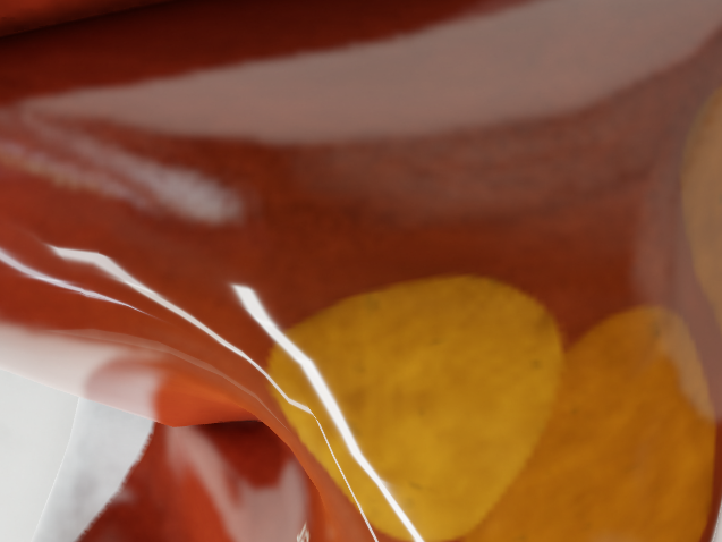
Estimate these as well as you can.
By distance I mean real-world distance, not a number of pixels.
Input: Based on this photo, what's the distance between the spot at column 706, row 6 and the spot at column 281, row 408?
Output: 47 millimeters
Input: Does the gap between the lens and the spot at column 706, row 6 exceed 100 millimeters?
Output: nope
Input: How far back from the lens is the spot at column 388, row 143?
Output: 77 millimeters
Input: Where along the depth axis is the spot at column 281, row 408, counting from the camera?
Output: 78 millimeters
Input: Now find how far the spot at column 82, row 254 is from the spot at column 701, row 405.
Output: 50 millimeters
